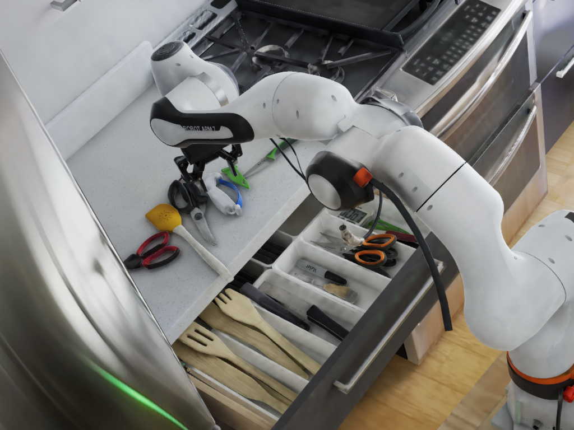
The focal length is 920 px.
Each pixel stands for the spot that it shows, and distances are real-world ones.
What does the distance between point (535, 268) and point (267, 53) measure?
1.161 meters

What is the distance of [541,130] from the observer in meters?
2.782

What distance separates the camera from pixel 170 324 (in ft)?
5.944

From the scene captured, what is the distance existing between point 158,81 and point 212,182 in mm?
353

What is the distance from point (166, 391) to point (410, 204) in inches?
20.15

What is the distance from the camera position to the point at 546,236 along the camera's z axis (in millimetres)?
1348

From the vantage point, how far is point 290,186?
200.0cm

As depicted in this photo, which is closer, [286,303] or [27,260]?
[27,260]

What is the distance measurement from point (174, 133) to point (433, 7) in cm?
86.8

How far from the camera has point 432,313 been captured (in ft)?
8.568

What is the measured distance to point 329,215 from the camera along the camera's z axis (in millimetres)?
2066

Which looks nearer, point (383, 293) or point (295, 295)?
point (383, 293)

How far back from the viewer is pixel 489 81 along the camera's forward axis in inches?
90.20

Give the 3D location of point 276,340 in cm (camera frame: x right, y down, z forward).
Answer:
(-2.1, 25.7, 187.7)

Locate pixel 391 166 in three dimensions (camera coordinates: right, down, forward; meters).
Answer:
(0.155, -0.073, 1.366)

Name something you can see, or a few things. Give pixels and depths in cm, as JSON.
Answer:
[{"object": "stove grate", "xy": [370, 88], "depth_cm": 210.0}, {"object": "wooden fork", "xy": [242, 309], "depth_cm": 192.6}, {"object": "utensils", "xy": [271, 301], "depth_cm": 193.9}]

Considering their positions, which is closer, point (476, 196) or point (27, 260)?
point (27, 260)

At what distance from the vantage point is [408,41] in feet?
7.110
